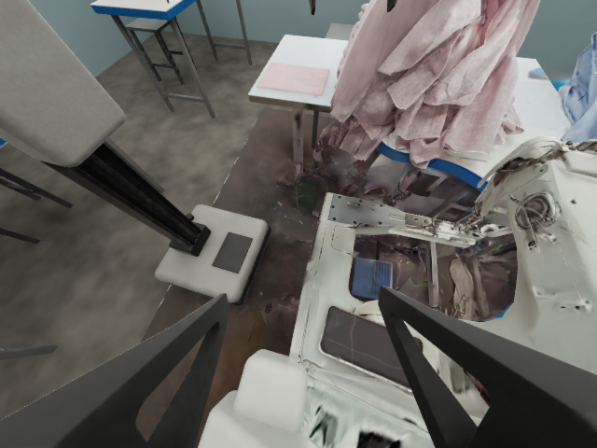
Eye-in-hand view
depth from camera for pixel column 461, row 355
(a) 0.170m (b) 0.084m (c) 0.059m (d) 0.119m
c
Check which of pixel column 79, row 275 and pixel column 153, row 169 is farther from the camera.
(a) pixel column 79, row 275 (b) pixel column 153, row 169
b
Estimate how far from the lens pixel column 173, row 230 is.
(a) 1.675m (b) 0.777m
b
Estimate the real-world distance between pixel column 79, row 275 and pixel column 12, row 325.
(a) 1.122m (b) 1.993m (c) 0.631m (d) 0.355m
d
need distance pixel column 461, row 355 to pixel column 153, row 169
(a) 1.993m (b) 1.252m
a
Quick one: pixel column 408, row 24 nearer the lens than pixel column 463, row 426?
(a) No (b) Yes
a
